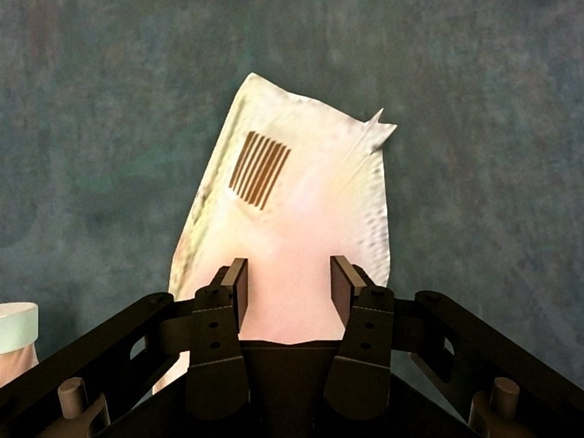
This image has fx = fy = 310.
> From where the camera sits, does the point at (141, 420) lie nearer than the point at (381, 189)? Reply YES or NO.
YES
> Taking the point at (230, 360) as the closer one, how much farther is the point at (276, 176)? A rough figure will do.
around 0.09 m
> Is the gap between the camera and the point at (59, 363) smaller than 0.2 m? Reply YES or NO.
YES
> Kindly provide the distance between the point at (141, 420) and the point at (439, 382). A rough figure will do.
around 0.09 m
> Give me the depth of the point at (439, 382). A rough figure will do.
around 0.10 m
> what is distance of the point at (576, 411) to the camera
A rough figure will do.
around 0.06 m
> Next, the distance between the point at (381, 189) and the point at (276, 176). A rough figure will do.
around 0.06 m
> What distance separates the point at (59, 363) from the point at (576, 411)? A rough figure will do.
around 0.12 m
